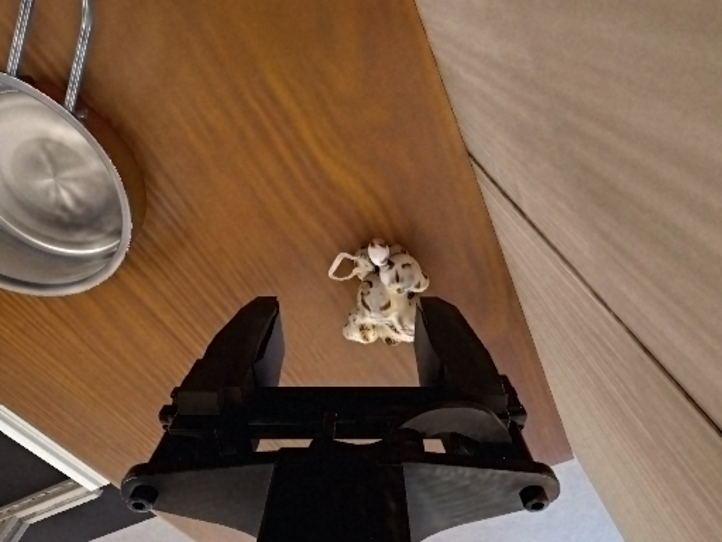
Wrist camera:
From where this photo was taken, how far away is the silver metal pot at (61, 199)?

18.7 cm

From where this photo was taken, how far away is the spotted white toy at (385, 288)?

18.3 cm

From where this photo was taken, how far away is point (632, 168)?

6.6 cm

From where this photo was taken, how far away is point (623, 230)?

7.8 cm

